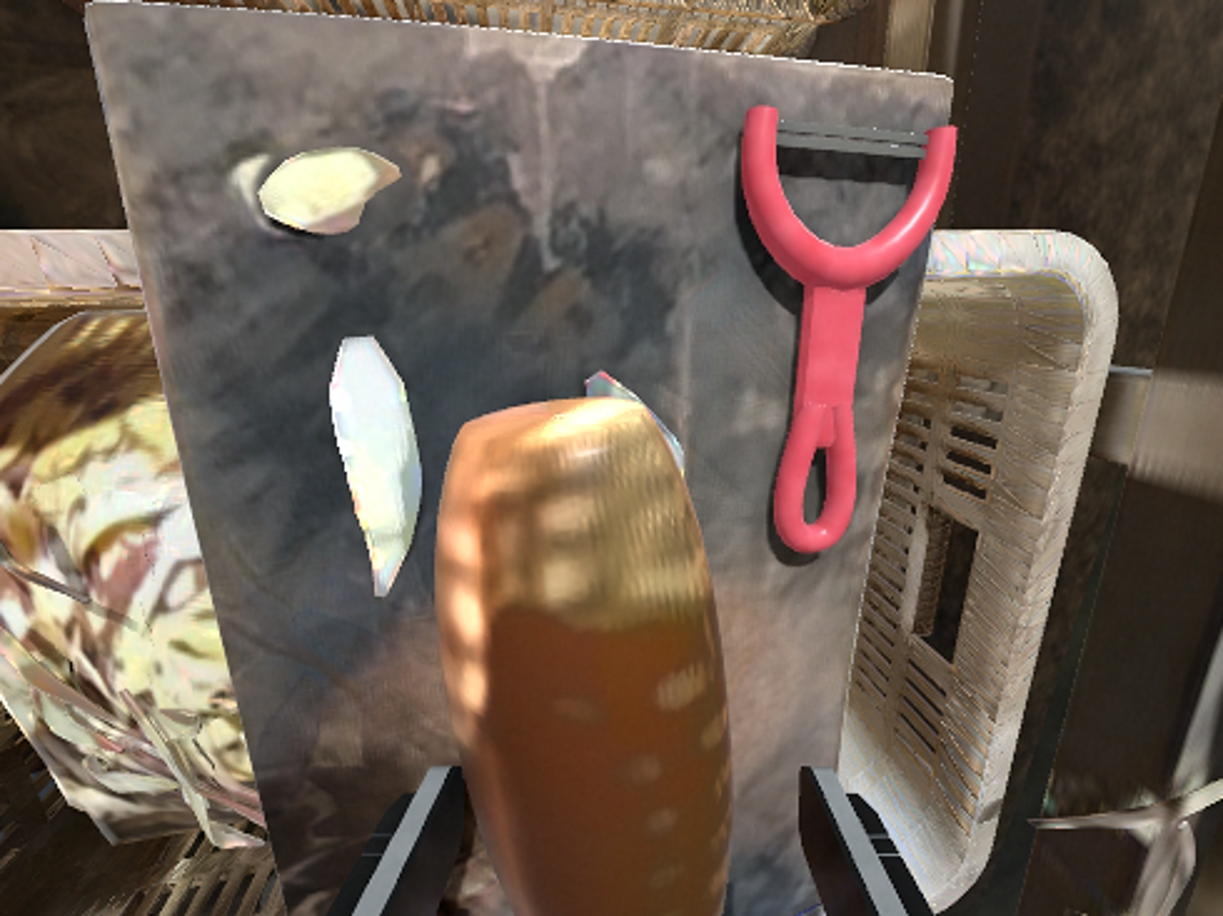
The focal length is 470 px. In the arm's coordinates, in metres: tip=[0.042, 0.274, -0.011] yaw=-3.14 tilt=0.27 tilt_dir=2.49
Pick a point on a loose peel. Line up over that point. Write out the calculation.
Loose peel: pixel (363, 363)
Where the gripper would land: (607, 666)
Error right in the image ~ -0.064 m
Error up in the image ~ 0.107 m
Image right, in the arm's axes = (cos(yaw), sin(yaw)) = (cos(-3.14), sin(-3.14)) = (-1.000, -0.002)
Image up, in the arm's axes = (-sin(yaw), cos(yaw)) = (0.002, -1.000)
Move = error right * image right + error up * image up = -0.064 * (-1.000, -0.002) + 0.107 * (0.002, -1.000) = (0.064, -0.107) m
Target = tip + move = (0.042, 0.274) + (0.064, -0.107) = (0.106, 0.167) m
Length of the move = sqrt(0.064**2 + (-0.107)**2) = 0.125 m
Already lined up (within 0.02 m)? 0.125 >= 0.02, so no
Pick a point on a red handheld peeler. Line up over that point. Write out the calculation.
Red handheld peeler: pixel (824, 343)
Where the gripper would land: (607, 666)
Error right in the image ~ 0.069 m
Error up in the image ~ 0.111 m
Image right, in the arm's axes = (cos(yaw), sin(yaw)) = (cos(-3.14), sin(-3.14)) = (-1.000, -0.002)
Image up, in the arm's axes = (-sin(yaw), cos(yaw)) = (0.002, -1.000)
Move = error right * image right + error up * image up = 0.069 * (-1.000, -0.002) + 0.111 * (0.002, -1.000) = (-0.069, -0.111) m
Target = tip + move = (0.042, 0.274) + (-0.069, -0.111) = (-0.027, 0.163) m
Length of the move = sqrt((-0.069)**2 + (-0.111)**2) = 0.131 m
Already lined up (within 0.02 m)? 0.131 >= 0.02, so no
